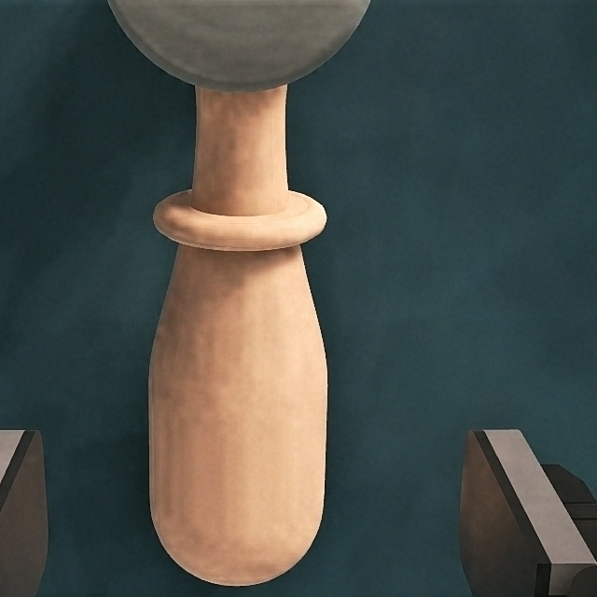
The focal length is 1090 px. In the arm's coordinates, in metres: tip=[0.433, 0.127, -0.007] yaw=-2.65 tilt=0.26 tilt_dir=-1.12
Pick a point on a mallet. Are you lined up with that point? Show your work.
Mallet: pixel (231, 350)
Going straight down, the gripper lands at: (251, 474)
Gap right in the picture ~ -0.003 m
Gap up in the picture ~ 0.020 m
Picture right, in the arm's axes = (cos(yaw), sin(yaw)) = (cos(-2.65), sin(-2.65)) = (-0.882, -0.472)
Picture up, in the arm's axes = (-sin(yaw), cos(yaw)) = (0.472, -0.882)
Move = gap right * picture right + gap up * picture up = -0.003 * (-0.882, -0.472) + 0.020 * (0.472, -0.882) = (0.012, -0.016) m
New position = tip + move = (0.433, 0.127) + (0.012, -0.016) = (0.445, 0.111) m
Length of the move = sqrt(0.012**2 + (-0.016)**2) = 0.02000 m
Lined up (within 0.02 m)? 0.02000 >= 0.02, so no
